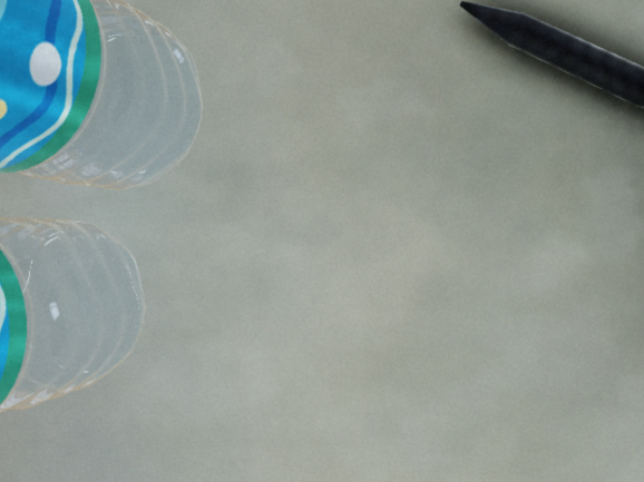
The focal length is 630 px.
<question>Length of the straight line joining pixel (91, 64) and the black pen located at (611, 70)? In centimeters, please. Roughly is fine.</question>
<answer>Approximately 14 centimeters</answer>
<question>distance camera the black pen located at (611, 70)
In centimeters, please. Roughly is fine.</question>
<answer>Approximately 17 centimeters</answer>
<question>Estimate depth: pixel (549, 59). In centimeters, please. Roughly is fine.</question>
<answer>Approximately 18 centimeters</answer>
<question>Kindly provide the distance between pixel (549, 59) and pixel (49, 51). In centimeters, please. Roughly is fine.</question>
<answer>Approximately 13 centimeters</answer>
